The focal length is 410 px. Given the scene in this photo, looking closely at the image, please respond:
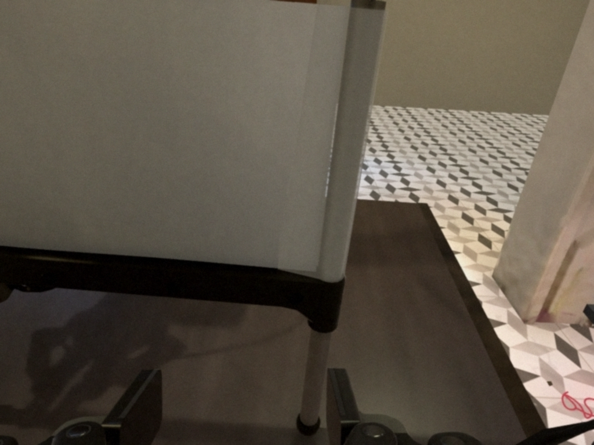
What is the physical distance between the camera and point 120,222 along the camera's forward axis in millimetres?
222

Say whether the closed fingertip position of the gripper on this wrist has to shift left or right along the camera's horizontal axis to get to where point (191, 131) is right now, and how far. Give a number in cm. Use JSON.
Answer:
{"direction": "left", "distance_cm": 3.1}

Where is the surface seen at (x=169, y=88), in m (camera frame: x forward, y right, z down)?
(0.181, -0.057, -0.059)

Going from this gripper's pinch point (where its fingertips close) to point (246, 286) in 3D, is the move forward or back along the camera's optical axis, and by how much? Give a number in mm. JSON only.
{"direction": "forward", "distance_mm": 77}

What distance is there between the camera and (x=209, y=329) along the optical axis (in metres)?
0.408

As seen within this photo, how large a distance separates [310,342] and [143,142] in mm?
156

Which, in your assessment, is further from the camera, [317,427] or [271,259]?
[317,427]

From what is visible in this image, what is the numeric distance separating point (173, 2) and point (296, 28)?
5.0 cm

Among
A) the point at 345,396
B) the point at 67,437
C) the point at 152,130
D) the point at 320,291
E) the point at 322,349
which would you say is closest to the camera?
the point at 67,437

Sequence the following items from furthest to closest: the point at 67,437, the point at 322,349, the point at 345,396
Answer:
the point at 322,349
the point at 345,396
the point at 67,437

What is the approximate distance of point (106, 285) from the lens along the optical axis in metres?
0.236

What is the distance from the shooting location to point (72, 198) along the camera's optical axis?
8.41 inches

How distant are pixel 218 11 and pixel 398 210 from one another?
54.3 centimetres

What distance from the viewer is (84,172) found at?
0.671 ft

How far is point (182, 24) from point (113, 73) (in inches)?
1.50

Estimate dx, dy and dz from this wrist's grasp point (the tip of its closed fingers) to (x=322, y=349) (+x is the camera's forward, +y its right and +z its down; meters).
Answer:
(0.103, 0.035, 0.018)

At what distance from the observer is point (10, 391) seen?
0.335 metres

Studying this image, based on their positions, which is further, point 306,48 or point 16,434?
point 16,434

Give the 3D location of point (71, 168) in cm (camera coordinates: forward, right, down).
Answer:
(20.3, -11.3, -2.7)

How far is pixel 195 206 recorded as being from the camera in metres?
0.215

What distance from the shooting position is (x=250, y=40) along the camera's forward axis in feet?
0.558

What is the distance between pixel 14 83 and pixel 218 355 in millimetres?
278

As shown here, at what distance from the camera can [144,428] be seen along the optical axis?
13.0 centimetres

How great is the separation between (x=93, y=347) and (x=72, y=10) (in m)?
0.313

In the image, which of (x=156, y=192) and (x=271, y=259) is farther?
(x=271, y=259)

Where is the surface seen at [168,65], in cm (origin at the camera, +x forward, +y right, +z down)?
(17.5, -5.5, -6.8)

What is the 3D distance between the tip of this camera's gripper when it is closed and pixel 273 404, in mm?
203
